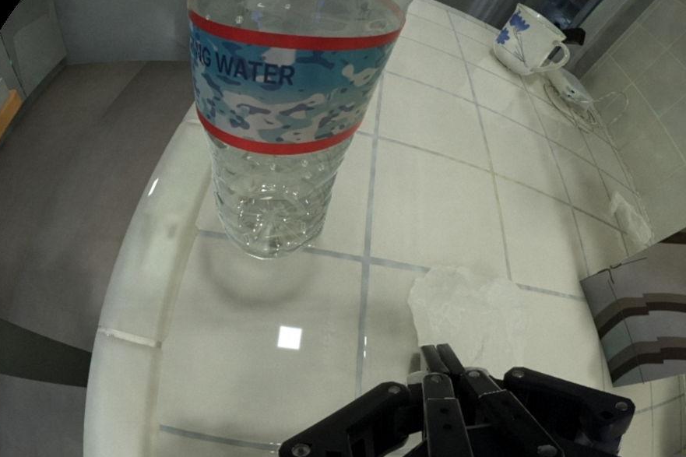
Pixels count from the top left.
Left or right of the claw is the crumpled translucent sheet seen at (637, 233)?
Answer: Right.
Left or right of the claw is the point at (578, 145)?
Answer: Right.
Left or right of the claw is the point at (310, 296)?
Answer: Left.
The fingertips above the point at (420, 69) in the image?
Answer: No.
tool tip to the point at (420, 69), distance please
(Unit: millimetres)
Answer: About 309 mm.
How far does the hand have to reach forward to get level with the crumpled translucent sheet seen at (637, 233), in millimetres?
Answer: About 149 mm.
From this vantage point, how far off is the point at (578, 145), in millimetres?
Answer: About 375 mm.
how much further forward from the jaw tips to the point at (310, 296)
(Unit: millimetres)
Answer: About 10 mm.
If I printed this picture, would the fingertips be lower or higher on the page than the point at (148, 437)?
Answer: Higher.
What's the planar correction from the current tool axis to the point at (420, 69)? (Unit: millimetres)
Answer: Right 19 mm, then up 256 mm.
